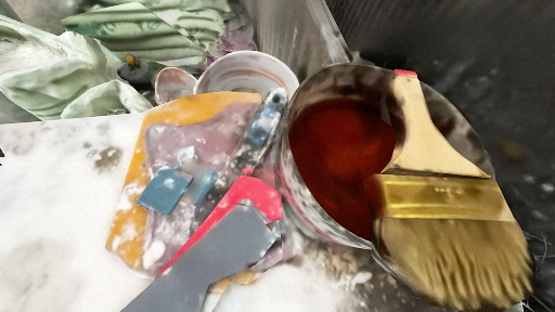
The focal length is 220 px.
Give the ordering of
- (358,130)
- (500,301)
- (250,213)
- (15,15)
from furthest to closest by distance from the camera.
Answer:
(15,15) → (358,130) → (250,213) → (500,301)

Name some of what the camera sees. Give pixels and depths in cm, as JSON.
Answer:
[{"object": "grey scraper", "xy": [199, 264], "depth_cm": 17.5}, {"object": "paint-splattered knife", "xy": [268, 113], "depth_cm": 23.7}, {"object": "flat orange sheet", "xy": [139, 236], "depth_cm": 18.6}, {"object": "paint brush", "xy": [437, 192], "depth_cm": 14.7}, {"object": "small blue block", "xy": [168, 195], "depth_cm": 19.6}, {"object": "red scraper", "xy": [270, 207], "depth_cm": 19.8}]

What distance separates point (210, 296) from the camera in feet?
0.571

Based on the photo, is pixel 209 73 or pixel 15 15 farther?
pixel 15 15

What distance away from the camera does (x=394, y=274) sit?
13.2cm

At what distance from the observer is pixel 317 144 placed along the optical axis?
0.762 feet

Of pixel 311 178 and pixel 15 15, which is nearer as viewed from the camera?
pixel 311 178

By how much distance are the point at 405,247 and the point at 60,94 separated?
2.937 feet

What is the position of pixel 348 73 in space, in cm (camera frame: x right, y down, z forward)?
(6.9, -8.1, 21.6)

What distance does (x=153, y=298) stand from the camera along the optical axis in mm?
165

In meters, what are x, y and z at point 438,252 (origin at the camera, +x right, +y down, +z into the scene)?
(0.097, 0.058, 0.133)

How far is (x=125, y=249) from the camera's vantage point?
181 millimetres

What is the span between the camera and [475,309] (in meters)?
0.122

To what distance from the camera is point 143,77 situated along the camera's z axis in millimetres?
865

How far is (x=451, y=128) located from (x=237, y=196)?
8.33 inches

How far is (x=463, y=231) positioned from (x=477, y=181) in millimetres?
39

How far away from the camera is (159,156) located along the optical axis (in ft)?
0.709

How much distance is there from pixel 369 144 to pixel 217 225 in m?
0.176
